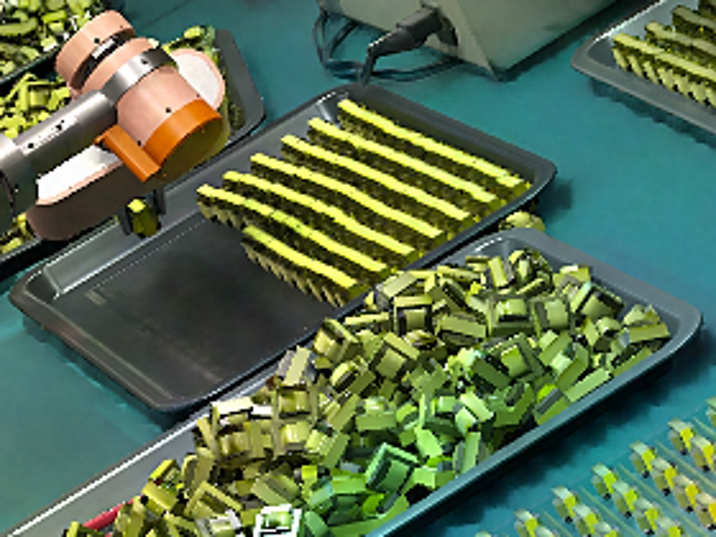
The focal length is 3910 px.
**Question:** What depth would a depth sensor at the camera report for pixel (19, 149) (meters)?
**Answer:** 2.25 m, roughly.

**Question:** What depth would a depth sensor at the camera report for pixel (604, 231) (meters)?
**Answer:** 2.33 m, roughly.

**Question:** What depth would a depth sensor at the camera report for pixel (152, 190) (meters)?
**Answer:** 2.53 m, roughly.

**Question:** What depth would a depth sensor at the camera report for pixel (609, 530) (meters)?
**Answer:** 1.92 m, roughly.

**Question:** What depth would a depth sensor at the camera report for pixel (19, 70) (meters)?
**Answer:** 3.14 m, roughly.

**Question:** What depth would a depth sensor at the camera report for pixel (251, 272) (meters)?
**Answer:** 2.54 m, roughly.

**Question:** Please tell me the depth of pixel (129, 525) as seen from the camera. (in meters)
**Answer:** 2.13 m from the camera.

